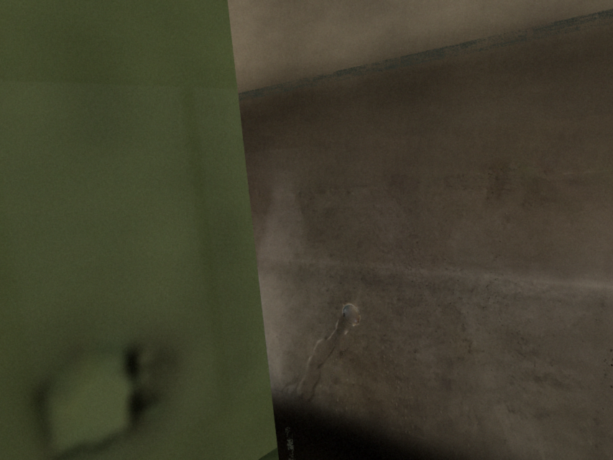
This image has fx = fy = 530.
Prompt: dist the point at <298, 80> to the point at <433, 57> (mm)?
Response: approx. 291 millimetres

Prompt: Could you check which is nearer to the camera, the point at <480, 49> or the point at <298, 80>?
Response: the point at <480, 49>

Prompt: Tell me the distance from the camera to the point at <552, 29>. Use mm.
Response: approx. 702 millimetres

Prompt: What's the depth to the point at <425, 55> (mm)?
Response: approx. 834 millimetres

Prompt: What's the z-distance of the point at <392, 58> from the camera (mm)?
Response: approx. 876 millimetres

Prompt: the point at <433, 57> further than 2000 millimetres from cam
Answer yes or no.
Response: no

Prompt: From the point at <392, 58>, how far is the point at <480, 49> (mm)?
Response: approx. 154 millimetres

